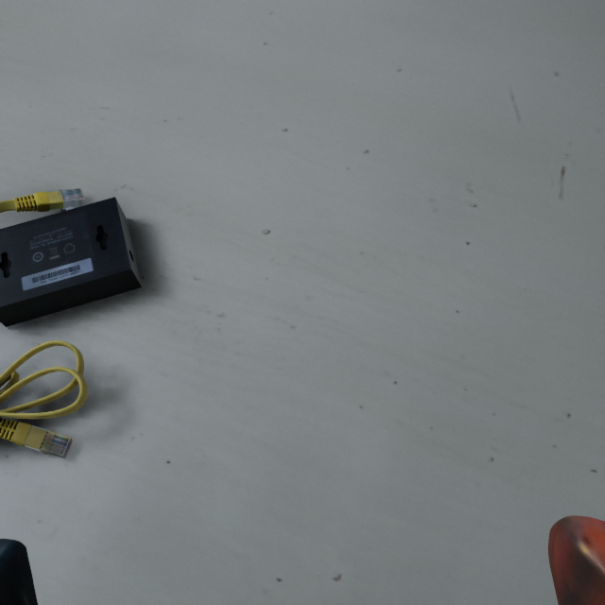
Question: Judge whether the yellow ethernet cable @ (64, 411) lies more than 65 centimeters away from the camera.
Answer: nope

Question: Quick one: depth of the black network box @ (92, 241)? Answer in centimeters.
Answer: approx. 39.9 centimeters

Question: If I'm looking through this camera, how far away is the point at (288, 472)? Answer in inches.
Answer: approx. 14.1 inches

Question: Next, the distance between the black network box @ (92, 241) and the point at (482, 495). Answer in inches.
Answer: approx. 10.1 inches

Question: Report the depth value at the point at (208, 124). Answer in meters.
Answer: approx. 0.462 meters

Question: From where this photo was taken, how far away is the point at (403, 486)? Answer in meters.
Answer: approx. 0.351 meters

